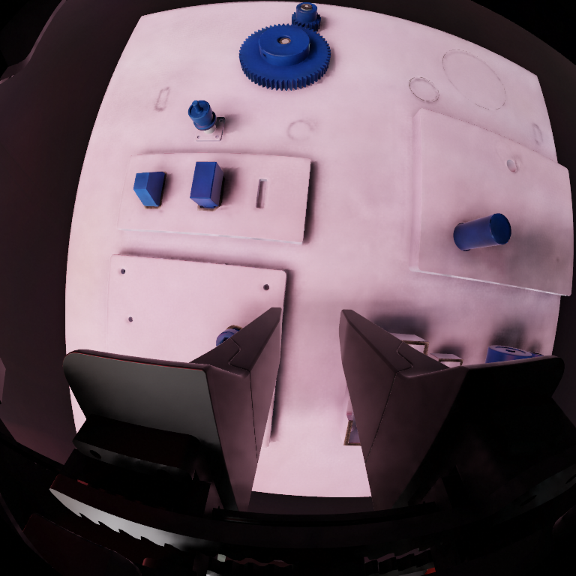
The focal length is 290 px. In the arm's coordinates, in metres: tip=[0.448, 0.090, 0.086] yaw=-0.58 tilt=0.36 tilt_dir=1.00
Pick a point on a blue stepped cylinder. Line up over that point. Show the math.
Blue stepped cylinder: at (209, 118)
Going straight down, the gripper lands at: (305, 307)
Gap right in the picture ~ -0.057 m
Gap up in the picture ~ 0.107 m
Picture right, in the arm's axes = (cos(yaw), sin(yaw)) = (cos(-0.58), sin(-0.58)) = (0.836, -0.548)
Picture up, in the arm's axes = (-sin(yaw), cos(yaw)) = (0.548, 0.836)
Move = gap right * picture right + gap up * picture up = -0.057 * (0.836, -0.548) + 0.107 * (0.548, 0.836) = (0.011, 0.121) m
Target = tip + move = (0.448, 0.090) + (0.011, 0.121) = (0.459, 0.211) m
Distance to move = sqrt(0.011**2 + 0.121**2) = 0.121 m
Lined up before the move (within 0.02 m)? 0.121 >= 0.02, so no
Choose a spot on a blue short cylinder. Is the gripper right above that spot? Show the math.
Blue short cylinder: at (481, 229)
Going straight down, the gripper lands at: (305, 307)
Gap right in the picture ~ 0.087 m
Gap up in the picture ~ 0.045 m
Picture right, in the arm's axes = (cos(yaw), sin(yaw)) = (cos(-0.58), sin(-0.58)) = (0.836, -0.548)
Picture up, in the arm's axes = (-sin(yaw), cos(yaw)) = (0.548, 0.836)
Move = gap right * picture right + gap up * picture up = 0.087 * (0.836, -0.548) + 0.045 * (0.548, 0.836) = (0.097, -0.010) m
Target = tip + move = (0.448, 0.090) + (0.097, -0.010) = (0.545, 0.080) m
Distance to move = sqrt(0.097**2 + (-0.010)**2) = 0.098 m
Lined up (within 0.02 m)? 0.098 >= 0.02, so no
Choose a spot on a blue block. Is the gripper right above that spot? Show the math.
Blue block: at (147, 193)
Going straight down, the gripper lands at: (305, 307)
Gap right in the picture ~ -0.089 m
Gap up in the picture ~ 0.063 m
Picture right, in the arm's axes = (cos(yaw), sin(yaw)) = (cos(-0.58), sin(-0.58)) = (0.836, -0.548)
Picture up, in the arm's axes = (-sin(yaw), cos(yaw)) = (0.548, 0.836)
Move = gap right * picture right + gap up * picture up = -0.089 * (0.836, -0.548) + 0.063 * (0.548, 0.836) = (-0.040, 0.101) m
Target = tip + move = (0.448, 0.090) + (-0.040, 0.101) = (0.408, 0.191) m
Distance to move = sqrt((-0.040)**2 + 0.101**2) = 0.109 m
Lined up (within 0.02 m)? 0.109 >= 0.02, so no
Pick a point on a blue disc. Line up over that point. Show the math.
Blue disc: at (274, 58)
Going straight down, the gripper lands at: (305, 307)
Gap right in the picture ~ -0.022 m
Gap up in the picture ~ 0.156 m
Picture right, in the arm's axes = (cos(yaw), sin(yaw)) = (cos(-0.58), sin(-0.58)) = (0.836, -0.548)
Picture up, in the arm's axes = (-sin(yaw), cos(yaw)) = (0.548, 0.836)
Move = gap right * picture right + gap up * picture up = -0.022 * (0.836, -0.548) + 0.156 * (0.548, 0.836) = (0.067, 0.142) m
Target = tip + move = (0.448, 0.090) + (0.067, 0.142) = (0.515, 0.232) m
Distance to move = sqrt(0.067**2 + 0.142**2) = 0.157 m
Lined up before the move (within 0.02 m)? 0.157 >= 0.02, so no
